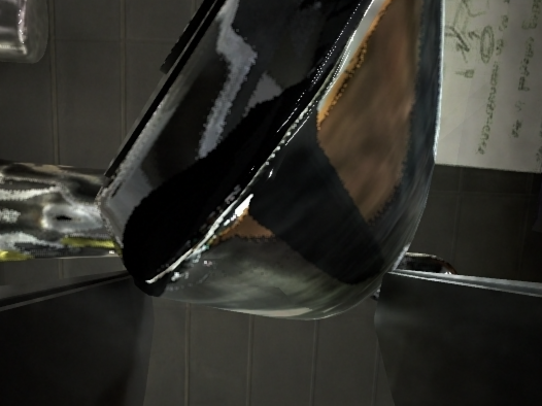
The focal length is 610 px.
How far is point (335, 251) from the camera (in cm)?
7.0
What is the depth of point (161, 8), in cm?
41.3
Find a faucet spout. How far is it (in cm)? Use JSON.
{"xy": [253, 218], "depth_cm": 5.2}
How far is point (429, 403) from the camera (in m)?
0.074
